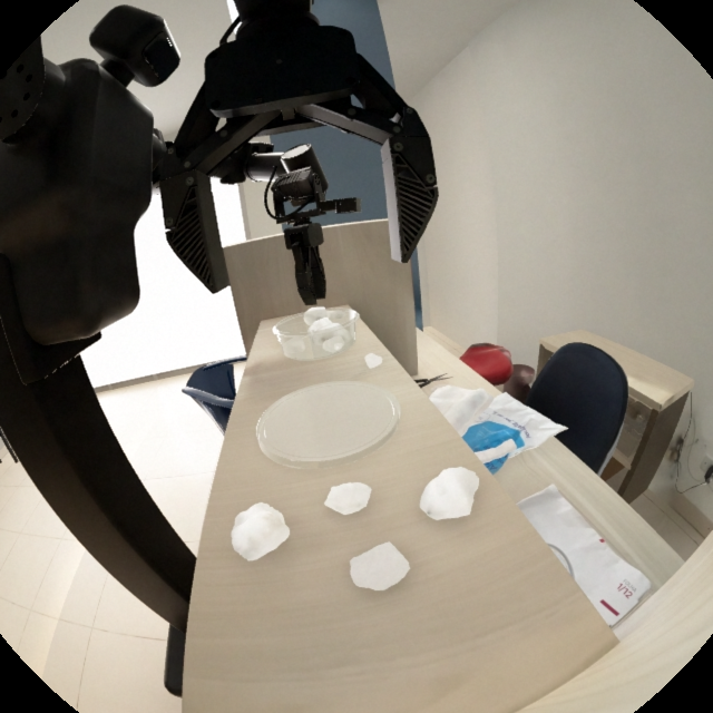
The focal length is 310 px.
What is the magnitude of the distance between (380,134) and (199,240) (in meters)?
0.117

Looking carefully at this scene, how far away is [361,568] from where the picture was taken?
0.155 m

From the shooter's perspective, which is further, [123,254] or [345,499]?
[123,254]

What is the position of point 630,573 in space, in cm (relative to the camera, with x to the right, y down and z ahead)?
(37.4, 29.6, 23.0)

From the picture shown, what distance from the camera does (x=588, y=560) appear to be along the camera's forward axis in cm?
28.6

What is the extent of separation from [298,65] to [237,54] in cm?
3.4

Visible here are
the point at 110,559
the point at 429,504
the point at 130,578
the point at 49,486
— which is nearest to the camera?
the point at 429,504

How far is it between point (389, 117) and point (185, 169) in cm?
11.9

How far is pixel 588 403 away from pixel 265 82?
2.754ft

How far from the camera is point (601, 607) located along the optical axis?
21.0cm

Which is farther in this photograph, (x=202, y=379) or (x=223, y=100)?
(x=202, y=379)

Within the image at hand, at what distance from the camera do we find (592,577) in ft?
0.852

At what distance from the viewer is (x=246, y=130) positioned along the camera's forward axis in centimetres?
13.6

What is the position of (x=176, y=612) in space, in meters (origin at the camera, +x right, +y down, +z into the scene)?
(-0.468, 0.665, 0.517)

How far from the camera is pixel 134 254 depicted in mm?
370

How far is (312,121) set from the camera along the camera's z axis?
151 mm

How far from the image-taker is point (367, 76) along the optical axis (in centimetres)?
12.6
